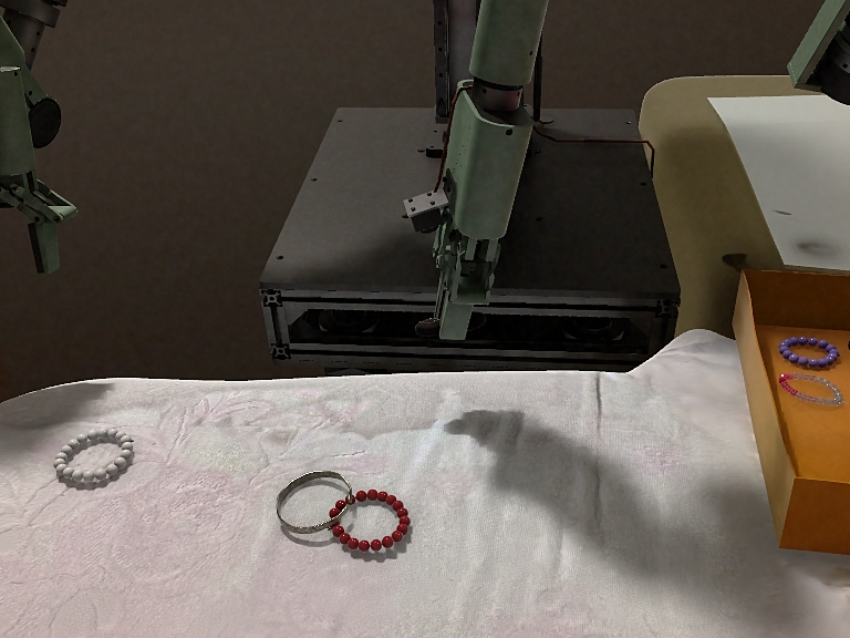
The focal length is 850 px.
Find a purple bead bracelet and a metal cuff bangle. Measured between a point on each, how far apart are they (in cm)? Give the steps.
Purple bead bracelet: at (833, 352), depth ≈ 84.7 cm
Metal cuff bangle: at (333, 475), depth ≈ 70.3 cm
Difference in the image plane ≈ 49.1 cm
Depth difference = 84.7 - 70.3 = 14.4 cm
Total distance = √(difference in the image plane² + depth difference²) = √(49.1² + 14.4²) = 51.2 cm
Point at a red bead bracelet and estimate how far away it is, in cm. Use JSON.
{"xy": [351, 543], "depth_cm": 64.5}
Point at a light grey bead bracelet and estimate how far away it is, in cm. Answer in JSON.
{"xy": [125, 445], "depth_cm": 74.9}
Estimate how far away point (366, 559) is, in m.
0.645
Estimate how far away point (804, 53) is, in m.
0.706
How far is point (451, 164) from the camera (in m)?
0.686
